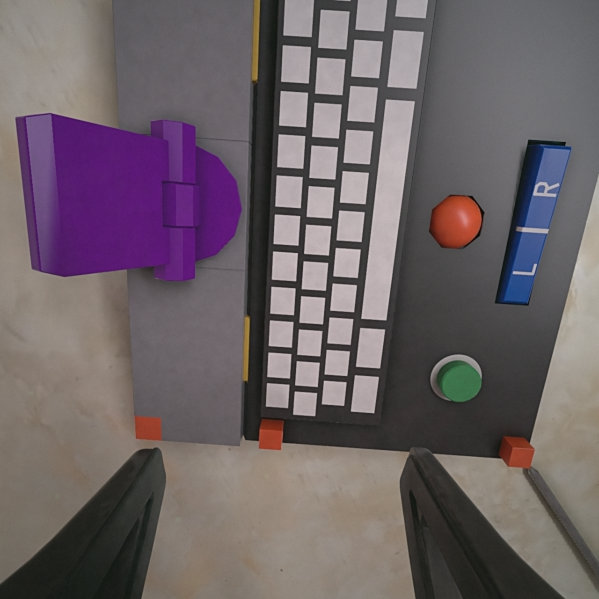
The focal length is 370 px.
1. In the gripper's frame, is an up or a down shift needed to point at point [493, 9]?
Move the gripper up.
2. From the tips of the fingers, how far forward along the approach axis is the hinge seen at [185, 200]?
6.2 cm from the fingertips.
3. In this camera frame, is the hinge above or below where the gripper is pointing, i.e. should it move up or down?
Move the hand up.
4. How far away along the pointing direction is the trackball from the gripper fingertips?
Approx. 7.0 cm.
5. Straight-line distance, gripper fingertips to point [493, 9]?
Point [493, 9] is 16.4 cm away.
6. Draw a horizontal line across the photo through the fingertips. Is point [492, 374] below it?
No.
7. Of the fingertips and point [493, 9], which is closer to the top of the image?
Point [493, 9] is nearer the top of the image than the fingertips.
